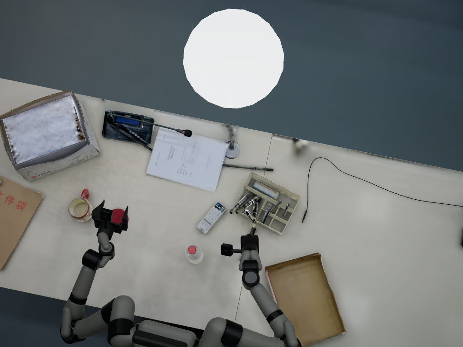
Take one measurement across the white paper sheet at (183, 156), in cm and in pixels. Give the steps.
True size ≈ 29.4 cm
Edge pixels: (152, 148), (221, 167)
Apparent size = √((221 − 152)² + (167 − 148)²) = 72 px
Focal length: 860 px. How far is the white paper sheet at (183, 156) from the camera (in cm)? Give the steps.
Depth = focal length × true size / apparent size = 860 × 29.4 / 72 = 351.2 cm
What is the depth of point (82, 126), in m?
3.413
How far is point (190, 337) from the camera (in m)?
2.884
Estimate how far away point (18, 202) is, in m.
3.508
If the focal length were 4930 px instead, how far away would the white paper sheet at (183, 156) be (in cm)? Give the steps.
Depth = focal length × true size / apparent size = 4930 × 29.4 / 72 = 2013.1 cm
